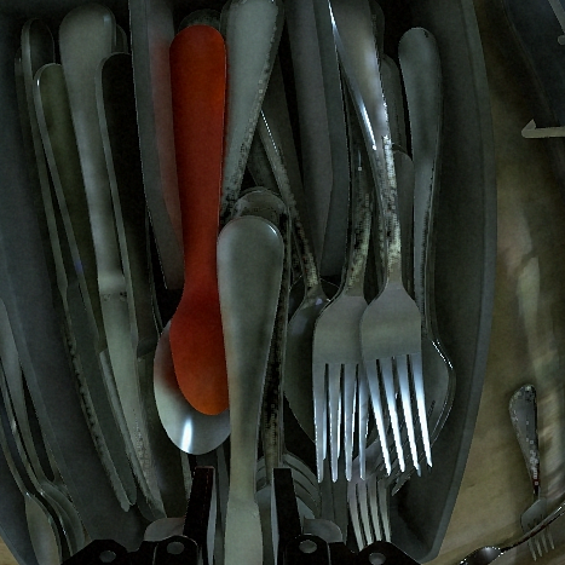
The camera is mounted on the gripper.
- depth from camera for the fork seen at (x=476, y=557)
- 248mm
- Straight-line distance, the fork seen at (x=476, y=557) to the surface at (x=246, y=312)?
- 294mm
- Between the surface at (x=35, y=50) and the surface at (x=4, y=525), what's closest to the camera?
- the surface at (x=35, y=50)
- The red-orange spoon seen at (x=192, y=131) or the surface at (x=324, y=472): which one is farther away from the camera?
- the surface at (x=324, y=472)
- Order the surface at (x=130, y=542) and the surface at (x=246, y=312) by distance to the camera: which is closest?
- the surface at (x=246, y=312)
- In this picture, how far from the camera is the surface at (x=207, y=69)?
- 137mm
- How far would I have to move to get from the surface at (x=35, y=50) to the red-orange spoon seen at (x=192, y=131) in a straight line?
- 78mm
